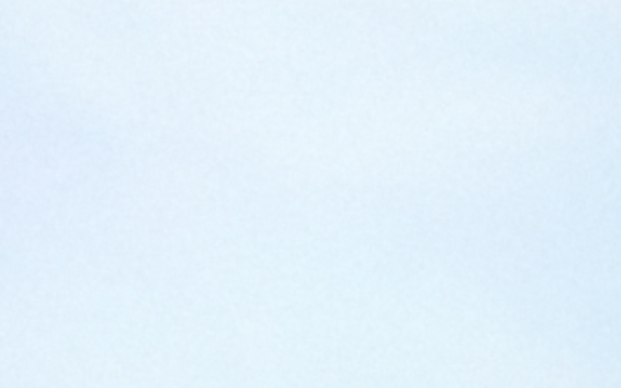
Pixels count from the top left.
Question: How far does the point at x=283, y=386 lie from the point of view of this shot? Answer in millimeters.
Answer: 176 millimeters

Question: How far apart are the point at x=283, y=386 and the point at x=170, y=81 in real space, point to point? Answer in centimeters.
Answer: 8.3 centimeters

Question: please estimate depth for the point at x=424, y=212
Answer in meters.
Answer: 0.211 meters

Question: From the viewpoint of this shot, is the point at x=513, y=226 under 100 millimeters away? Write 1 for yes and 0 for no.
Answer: 0

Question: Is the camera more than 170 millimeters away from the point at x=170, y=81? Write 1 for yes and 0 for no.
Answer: 1

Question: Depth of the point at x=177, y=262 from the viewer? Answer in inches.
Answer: 7.7 inches

